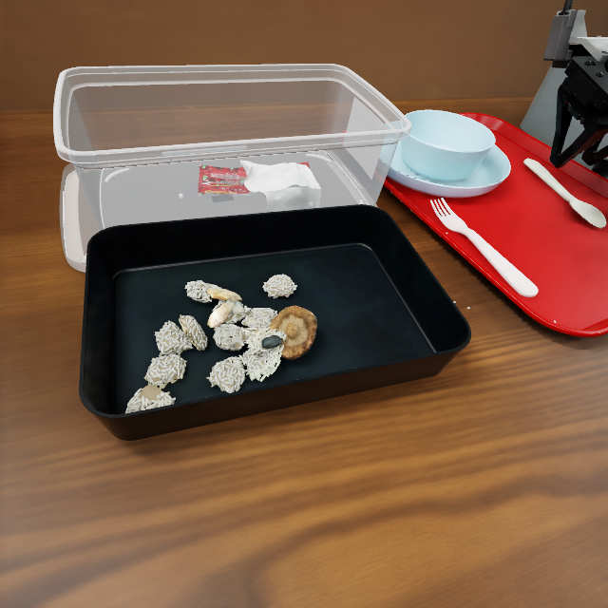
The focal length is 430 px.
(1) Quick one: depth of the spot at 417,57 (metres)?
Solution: 0.721
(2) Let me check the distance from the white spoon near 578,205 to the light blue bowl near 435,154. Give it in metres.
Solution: 0.194
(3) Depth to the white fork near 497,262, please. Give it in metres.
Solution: 0.441
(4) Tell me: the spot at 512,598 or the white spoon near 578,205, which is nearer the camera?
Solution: spot at 512,598
